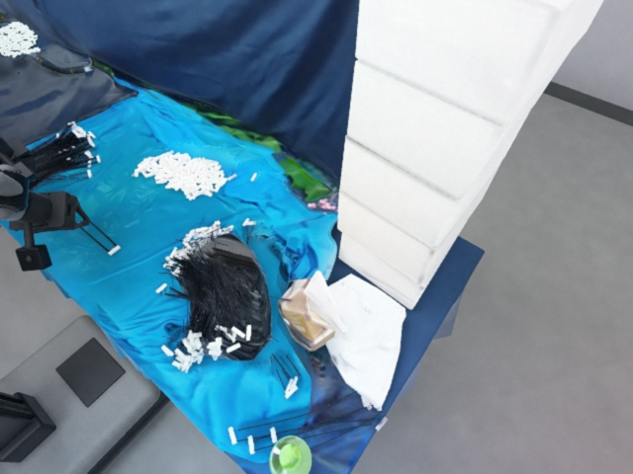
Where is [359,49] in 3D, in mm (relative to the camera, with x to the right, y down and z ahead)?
(58, -254, 479)

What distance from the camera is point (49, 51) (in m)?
1.42

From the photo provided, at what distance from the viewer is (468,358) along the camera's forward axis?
149.8 centimetres

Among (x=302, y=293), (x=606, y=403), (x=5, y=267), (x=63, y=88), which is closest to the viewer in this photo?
(x=302, y=293)

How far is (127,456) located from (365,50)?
1522 mm

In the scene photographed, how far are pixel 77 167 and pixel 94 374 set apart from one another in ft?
2.35

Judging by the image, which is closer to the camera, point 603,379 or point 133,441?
point 133,441

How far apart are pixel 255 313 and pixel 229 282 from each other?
96 millimetres

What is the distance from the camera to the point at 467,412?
4.535 feet

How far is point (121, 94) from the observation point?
125.9 cm

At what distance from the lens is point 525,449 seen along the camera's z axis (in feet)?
4.31

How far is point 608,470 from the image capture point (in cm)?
128.1

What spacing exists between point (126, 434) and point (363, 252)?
1.08m

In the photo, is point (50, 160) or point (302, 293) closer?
point (302, 293)

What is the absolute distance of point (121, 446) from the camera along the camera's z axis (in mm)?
1210

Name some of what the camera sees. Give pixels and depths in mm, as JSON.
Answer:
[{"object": "white sheet", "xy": [358, 307], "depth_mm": 794}, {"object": "white box", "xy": [391, 128], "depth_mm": 523}]

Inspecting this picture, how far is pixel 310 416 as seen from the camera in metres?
0.70

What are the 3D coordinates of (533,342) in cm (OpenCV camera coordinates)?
(94.8, 46.0, 154.4)
